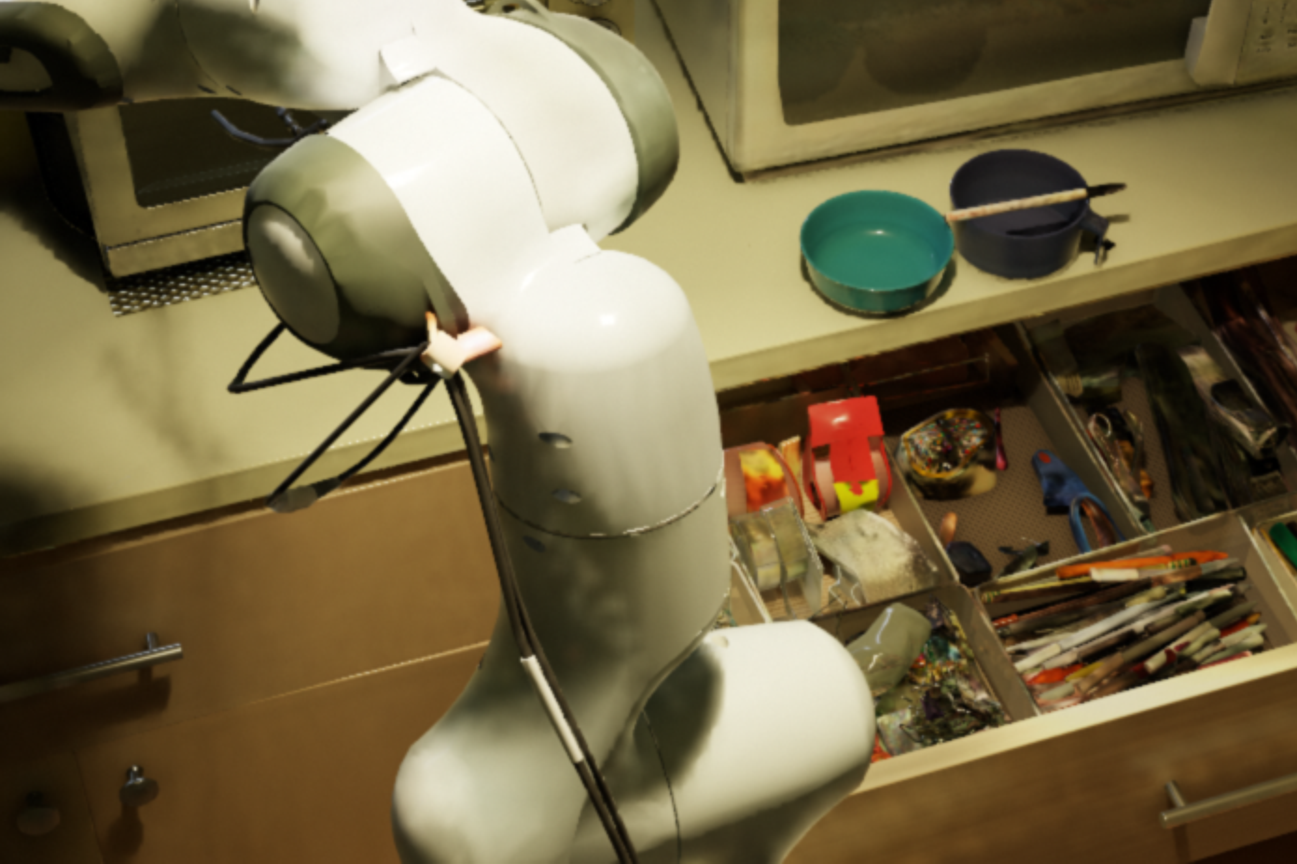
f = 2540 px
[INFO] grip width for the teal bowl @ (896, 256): 0.11 m
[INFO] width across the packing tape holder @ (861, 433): 0.07 m
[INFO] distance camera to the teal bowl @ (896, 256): 1.97 m
